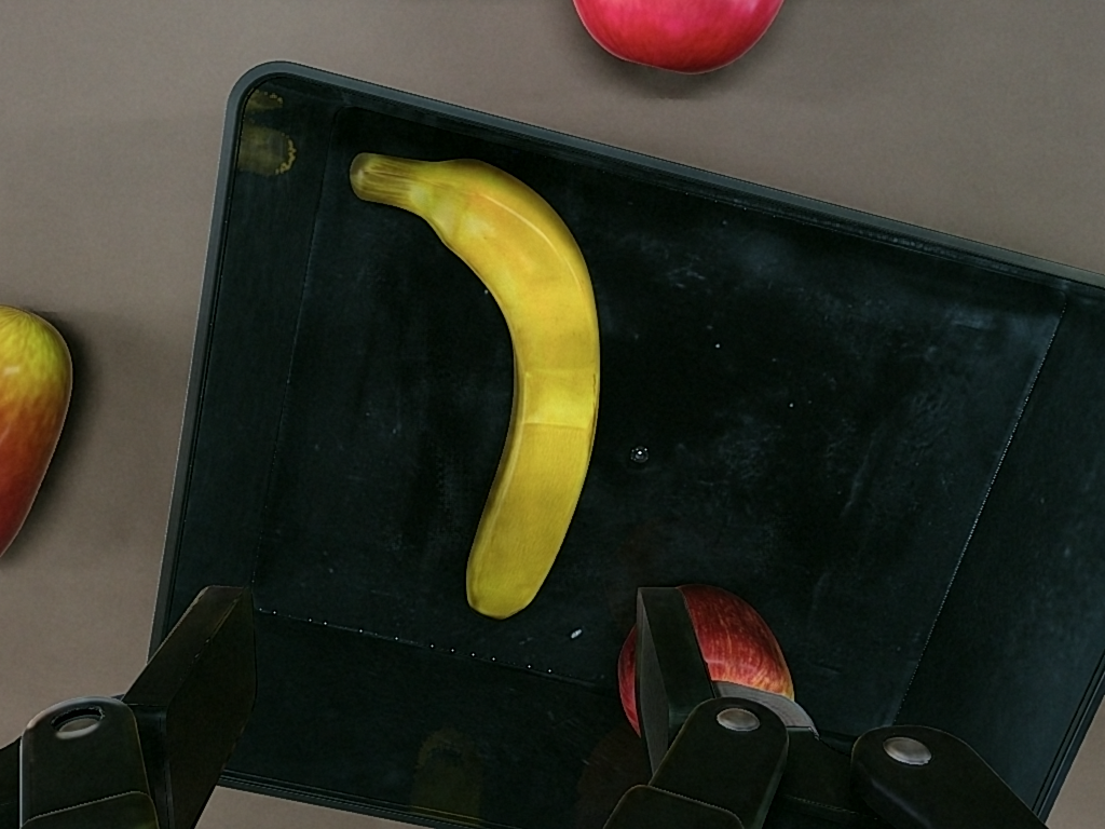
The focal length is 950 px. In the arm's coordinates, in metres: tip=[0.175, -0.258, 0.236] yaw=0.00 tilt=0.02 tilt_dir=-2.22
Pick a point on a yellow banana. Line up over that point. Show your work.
Yellow banana: pixel (539, 311)
Spot straight below the gripper: (502, 335)
Offset right in the picture ≈ 0.015 m
Offset up in the picture ≈ 0.017 m
Picture right, in the arm's axes = (cos(yaw), sin(yaw)) = (cos(0.00), sin(0.00)) = (1.000, 0.000)
Picture up, in the arm's axes = (-sin(yaw), cos(yaw)) = (0.000, 1.000)
Move = offset right × picture right + offset up × picture up = 0.015 × (1.000, 0.000) + 0.017 × (0.000, 1.000) = (0.015, 0.017) m
New position = tip + move = (0.175, -0.258) + (0.015, 0.017) = (0.190, -0.241) m
Length of the move = √(0.015² + 0.017²) = 0.023 m
Lined up to begin with (within 0.02 m)? 0.023 ≥ 0.02, so no
